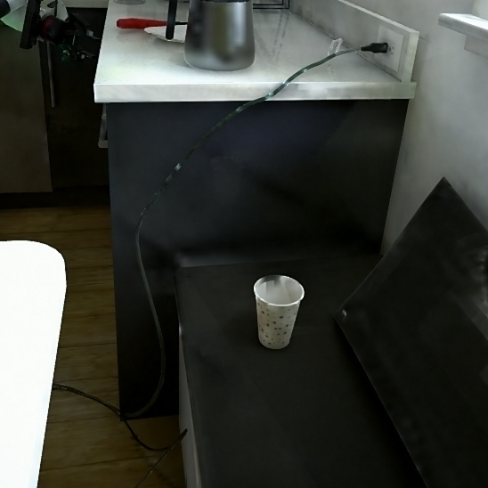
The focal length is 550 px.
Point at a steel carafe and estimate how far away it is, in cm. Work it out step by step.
Position in the image: (211, 20)
Opposite edges: (166, 23), (253, 24)
Size in pixels = sqrt((253 - 166)^2 + (24 - 23)^2) = 87 px
Physical size ≈ 18.2 cm
Distance = focal length * physical size / size in pixels = 550 * 18.2 / 87 = 115.1 cm
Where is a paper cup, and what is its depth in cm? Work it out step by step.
Position in the image: (282, 296)
Opposite edges: (278, 275), (278, 349)
Size in pixels = 349 - 275 = 74 px
Physical size ≈ 13.3 cm
Distance = focal length * physical size / size in pixels = 550 * 13.3 / 74 = 98.9 cm
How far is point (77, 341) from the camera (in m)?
1.70
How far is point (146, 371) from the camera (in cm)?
138.8
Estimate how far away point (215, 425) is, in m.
0.86
